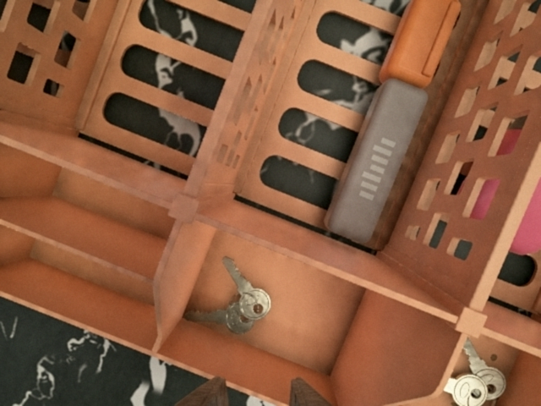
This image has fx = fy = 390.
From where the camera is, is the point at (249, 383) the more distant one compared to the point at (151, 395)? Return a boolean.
False
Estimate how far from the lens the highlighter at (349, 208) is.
About 166 mm.
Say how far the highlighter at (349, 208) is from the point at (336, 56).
About 73 mm.
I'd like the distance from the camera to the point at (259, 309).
About 192 mm.
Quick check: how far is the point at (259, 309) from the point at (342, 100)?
About 110 mm.
